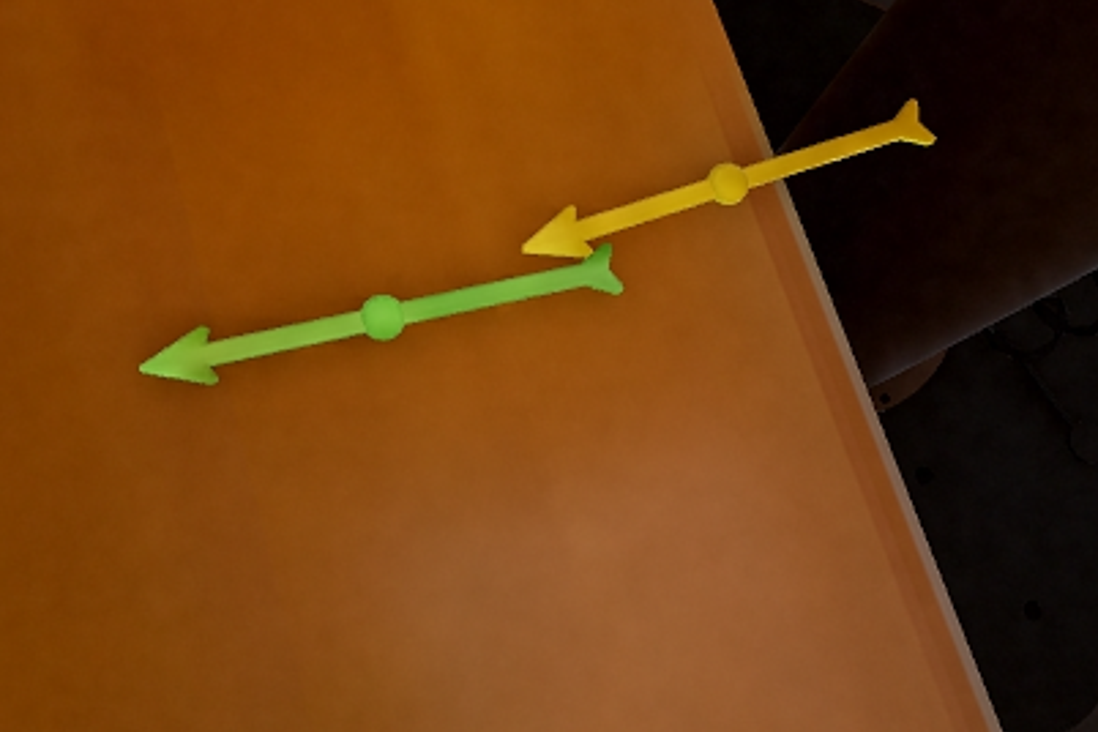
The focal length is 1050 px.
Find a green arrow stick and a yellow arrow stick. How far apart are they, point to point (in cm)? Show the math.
Green arrow stick: pixel (383, 312), depth ≈ 21.2 cm
Yellow arrow stick: pixel (722, 187), depth ≈ 22.7 cm
Difference across the image ≈ 7.7 cm
Depth difference = 22.7 - 21.2 = 1.5 cm
Distance = √(difference across the image² + depth difference²) = √(7.7² + 1.5²) = 7.8 cm
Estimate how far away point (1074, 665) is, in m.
0.670
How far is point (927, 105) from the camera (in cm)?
42.4
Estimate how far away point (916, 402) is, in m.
0.708
